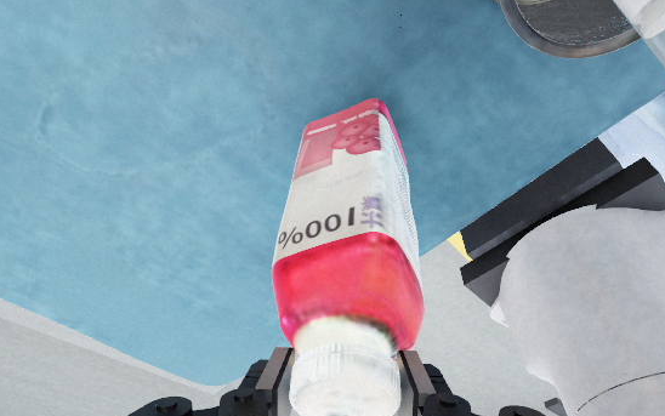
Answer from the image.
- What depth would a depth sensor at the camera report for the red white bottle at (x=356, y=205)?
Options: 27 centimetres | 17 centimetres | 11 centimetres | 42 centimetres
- 17 centimetres
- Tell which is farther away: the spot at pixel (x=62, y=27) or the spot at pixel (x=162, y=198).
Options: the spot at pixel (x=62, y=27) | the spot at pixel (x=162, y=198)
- the spot at pixel (x=162, y=198)
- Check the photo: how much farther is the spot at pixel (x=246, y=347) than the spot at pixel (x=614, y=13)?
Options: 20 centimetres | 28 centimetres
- 28 centimetres
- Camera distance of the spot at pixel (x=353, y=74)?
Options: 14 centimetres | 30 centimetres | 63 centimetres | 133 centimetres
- 30 centimetres
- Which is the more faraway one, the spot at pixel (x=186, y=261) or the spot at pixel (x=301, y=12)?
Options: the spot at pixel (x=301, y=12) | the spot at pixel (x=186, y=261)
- the spot at pixel (x=186, y=261)
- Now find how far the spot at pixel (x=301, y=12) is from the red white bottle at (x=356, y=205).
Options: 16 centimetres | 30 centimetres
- 16 centimetres
